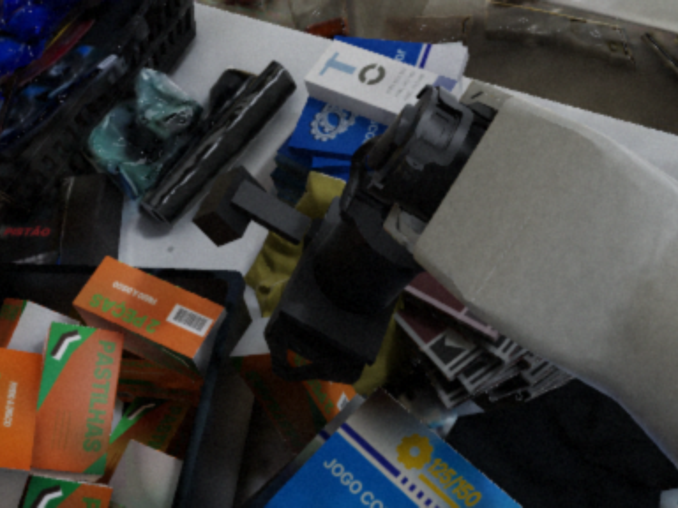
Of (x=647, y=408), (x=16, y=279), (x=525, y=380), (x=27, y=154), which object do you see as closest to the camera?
(x=647, y=408)

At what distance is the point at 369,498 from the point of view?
0.525 metres

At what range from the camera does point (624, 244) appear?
13.00 inches

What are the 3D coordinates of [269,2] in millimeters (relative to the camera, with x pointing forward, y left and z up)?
(2026, 159, 574)

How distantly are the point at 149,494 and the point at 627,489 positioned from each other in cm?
32.0

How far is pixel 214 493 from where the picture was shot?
644 mm

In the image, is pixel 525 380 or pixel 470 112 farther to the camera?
pixel 525 380

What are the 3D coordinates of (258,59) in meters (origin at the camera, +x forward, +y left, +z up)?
(0.949, 0.086, 0.208)

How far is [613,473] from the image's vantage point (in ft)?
1.931

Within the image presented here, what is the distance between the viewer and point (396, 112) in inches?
27.96

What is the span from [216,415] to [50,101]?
0.365 meters

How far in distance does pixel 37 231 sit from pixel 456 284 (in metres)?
0.551

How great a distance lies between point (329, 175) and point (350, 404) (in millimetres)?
243

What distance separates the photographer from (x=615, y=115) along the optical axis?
5.400ft

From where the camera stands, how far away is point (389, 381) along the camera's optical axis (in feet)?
2.280

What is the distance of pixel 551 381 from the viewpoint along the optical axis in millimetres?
661

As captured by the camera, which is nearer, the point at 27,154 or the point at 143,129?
the point at 27,154
